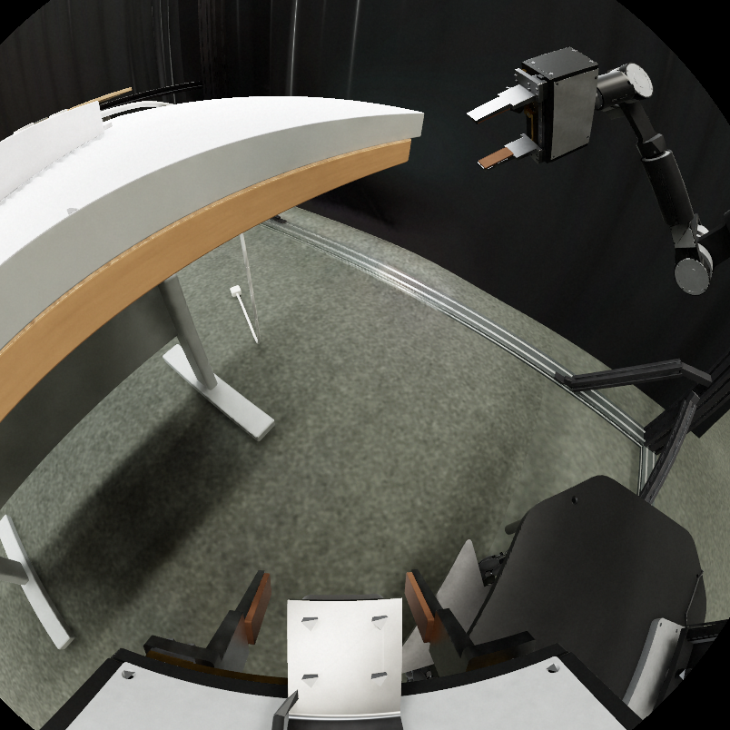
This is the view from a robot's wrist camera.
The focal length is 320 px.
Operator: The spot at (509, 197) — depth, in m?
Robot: 0.893m, roughly.
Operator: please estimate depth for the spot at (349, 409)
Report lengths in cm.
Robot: It's 76.5cm away.
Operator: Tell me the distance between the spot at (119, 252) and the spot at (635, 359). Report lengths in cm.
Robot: The distance is about 136.4cm.
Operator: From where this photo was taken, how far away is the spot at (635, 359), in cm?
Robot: Somewhere near 90.6cm.
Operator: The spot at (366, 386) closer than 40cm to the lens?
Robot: no
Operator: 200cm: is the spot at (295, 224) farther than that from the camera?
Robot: no
